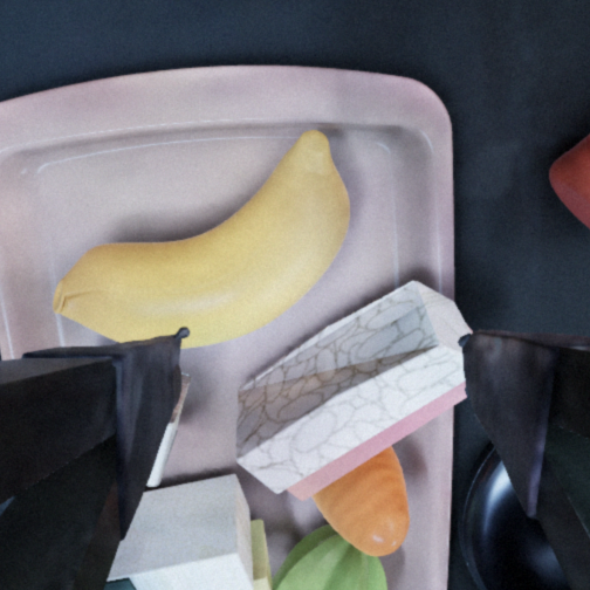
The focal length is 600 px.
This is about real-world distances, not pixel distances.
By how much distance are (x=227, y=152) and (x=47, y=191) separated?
60 mm

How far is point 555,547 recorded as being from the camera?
0.241 feet

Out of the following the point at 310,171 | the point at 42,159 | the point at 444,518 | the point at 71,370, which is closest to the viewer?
the point at 71,370

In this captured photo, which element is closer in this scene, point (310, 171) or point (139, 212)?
point (310, 171)

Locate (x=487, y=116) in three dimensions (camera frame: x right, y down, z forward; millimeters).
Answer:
(61, -56, 189)

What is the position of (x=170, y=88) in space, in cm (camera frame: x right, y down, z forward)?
(-3.6, -6.0, 17.4)

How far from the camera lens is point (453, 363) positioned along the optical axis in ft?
0.536

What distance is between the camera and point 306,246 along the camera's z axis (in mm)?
167

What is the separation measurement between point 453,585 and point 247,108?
20.1cm

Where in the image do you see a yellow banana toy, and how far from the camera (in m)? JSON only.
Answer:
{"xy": [158, 293], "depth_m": 0.168}

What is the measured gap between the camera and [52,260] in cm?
19.9

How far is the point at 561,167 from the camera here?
0.574 ft

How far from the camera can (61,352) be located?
7.3 cm

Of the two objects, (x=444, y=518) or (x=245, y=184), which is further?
(x=444, y=518)

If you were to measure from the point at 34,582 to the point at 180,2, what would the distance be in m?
0.165

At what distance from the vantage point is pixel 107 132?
17.8 centimetres

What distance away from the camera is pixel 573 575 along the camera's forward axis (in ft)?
0.228

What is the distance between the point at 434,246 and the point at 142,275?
0.297ft
